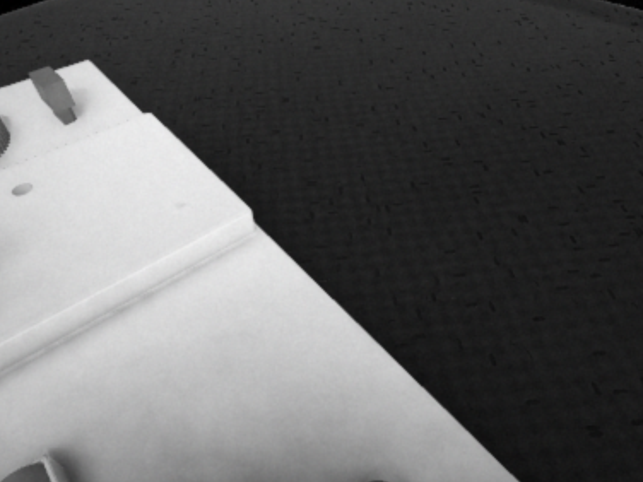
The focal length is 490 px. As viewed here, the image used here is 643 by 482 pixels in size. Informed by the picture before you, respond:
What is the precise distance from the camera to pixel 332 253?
22.9cm

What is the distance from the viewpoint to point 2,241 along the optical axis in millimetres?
214

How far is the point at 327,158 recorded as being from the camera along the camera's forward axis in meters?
0.28

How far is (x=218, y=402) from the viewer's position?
0.17 meters

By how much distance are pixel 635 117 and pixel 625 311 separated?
0.16 meters

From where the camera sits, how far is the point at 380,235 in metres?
0.24

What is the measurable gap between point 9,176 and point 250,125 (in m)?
0.13

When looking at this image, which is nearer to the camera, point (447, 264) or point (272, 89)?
point (447, 264)

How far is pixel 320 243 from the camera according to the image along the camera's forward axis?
0.768 feet

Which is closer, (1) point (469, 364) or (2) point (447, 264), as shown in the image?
(1) point (469, 364)

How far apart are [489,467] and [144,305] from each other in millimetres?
145

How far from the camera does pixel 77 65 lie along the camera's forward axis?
348mm

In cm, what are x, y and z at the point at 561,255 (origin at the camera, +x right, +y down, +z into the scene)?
(11.2, 0.7, 22.3)

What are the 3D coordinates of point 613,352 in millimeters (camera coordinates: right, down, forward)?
(116, 45, 188)

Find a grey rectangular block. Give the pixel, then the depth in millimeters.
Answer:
(57, 103), 286 millimeters

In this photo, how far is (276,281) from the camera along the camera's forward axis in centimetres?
21.0

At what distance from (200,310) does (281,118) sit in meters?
0.15

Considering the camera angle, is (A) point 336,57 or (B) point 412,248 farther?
(A) point 336,57
